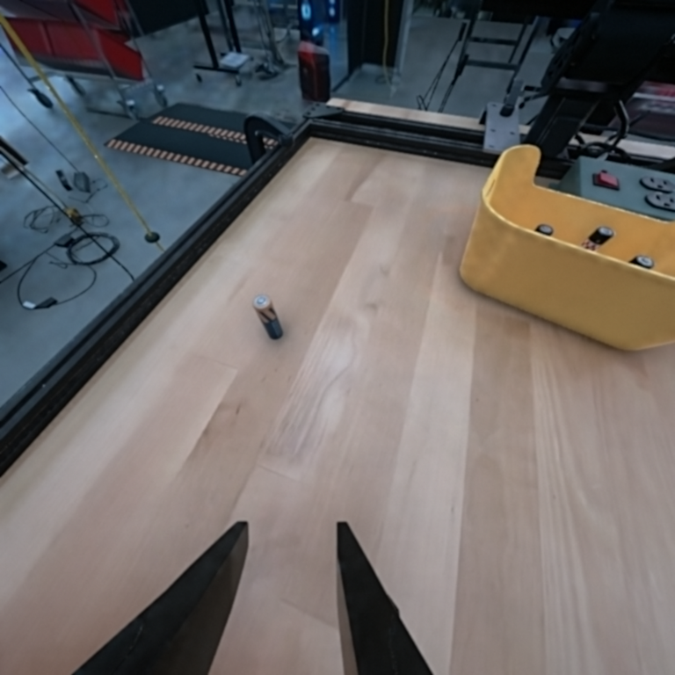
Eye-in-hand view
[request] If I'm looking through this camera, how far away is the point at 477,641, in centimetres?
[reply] 12.6 centimetres.
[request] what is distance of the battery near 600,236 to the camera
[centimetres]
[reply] 21.1 centimetres.
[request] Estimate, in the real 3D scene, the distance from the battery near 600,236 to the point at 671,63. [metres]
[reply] 0.747 metres.
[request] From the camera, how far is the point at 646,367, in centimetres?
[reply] 20.3 centimetres.
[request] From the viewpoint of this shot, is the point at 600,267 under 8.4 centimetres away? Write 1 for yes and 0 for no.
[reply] 0
